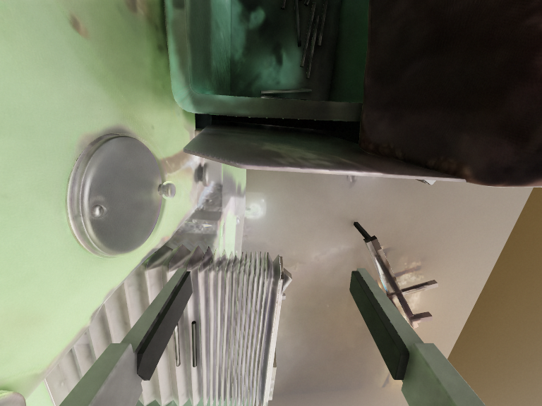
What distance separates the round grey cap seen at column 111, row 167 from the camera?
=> 181 millimetres.
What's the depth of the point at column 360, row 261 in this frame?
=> 1641 millimetres.
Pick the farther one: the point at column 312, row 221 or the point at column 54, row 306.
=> The point at column 312, row 221.
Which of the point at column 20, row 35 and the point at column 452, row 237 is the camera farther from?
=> The point at column 452, row 237.
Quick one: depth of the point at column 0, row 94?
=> 113 millimetres.
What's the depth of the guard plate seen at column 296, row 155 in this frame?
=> 164 millimetres.
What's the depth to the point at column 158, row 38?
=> 241 millimetres.
